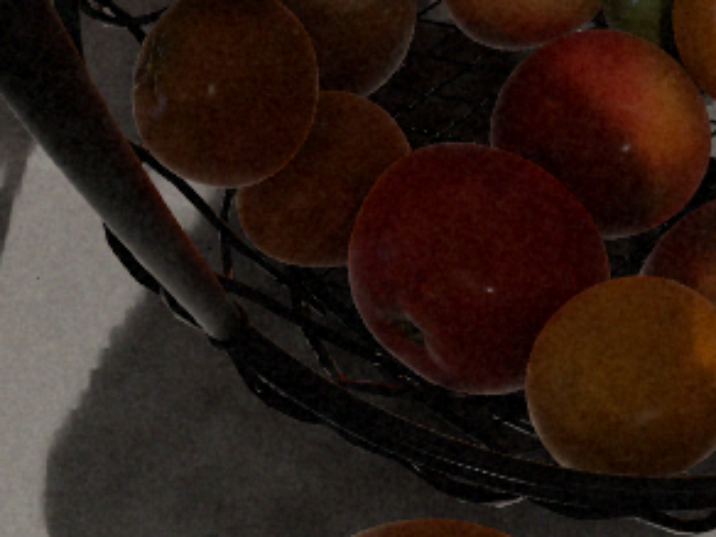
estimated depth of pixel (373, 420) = 14 centimetres
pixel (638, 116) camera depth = 18 centimetres
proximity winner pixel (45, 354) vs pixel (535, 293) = pixel (535, 293)
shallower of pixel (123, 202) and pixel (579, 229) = pixel (123, 202)
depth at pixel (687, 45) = 18 centimetres
